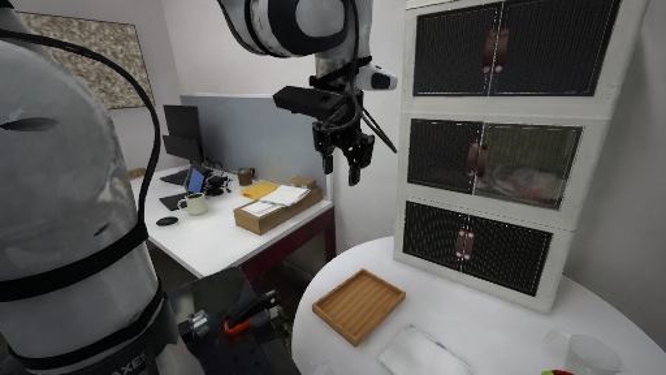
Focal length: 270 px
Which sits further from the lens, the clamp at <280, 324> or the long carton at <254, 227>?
the long carton
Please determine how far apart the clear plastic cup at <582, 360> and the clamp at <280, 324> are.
around 618 mm
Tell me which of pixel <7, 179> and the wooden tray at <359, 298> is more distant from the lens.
the wooden tray at <359, 298>
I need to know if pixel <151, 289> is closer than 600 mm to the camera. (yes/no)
yes
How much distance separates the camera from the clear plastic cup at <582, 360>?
around 553 mm
